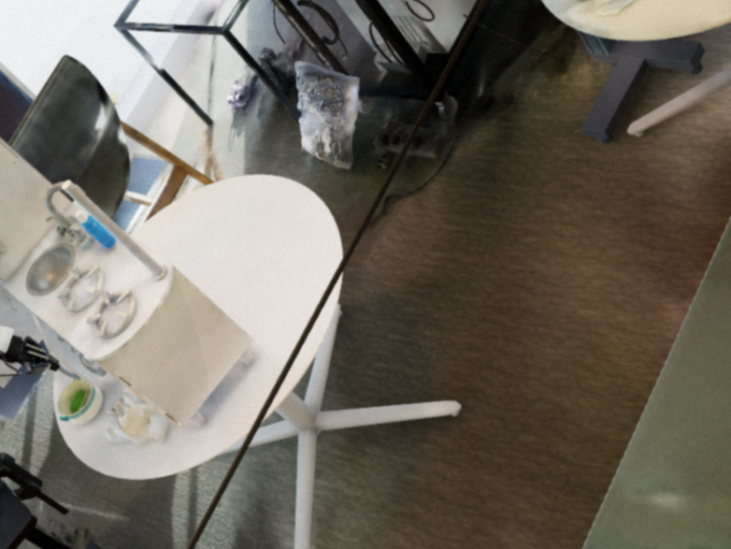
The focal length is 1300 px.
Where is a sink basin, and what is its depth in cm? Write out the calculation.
Location: (43, 282)
Opposite edges: (28, 292), (72, 247)
Apparent size = √((72 − 28)² + (292 − 247)²) = 63 px
Physical size ≈ 16.5 cm
Distance = focal length × physical size ÷ apparent size = 1300 × 16.5 ÷ 63 = 340.5 cm
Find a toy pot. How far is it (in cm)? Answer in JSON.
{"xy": [86, 412], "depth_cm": 366.8}
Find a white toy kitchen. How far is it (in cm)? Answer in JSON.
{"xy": [4, 197], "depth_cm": 338.0}
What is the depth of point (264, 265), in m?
3.635
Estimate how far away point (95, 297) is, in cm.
320.4
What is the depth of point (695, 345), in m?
3.010
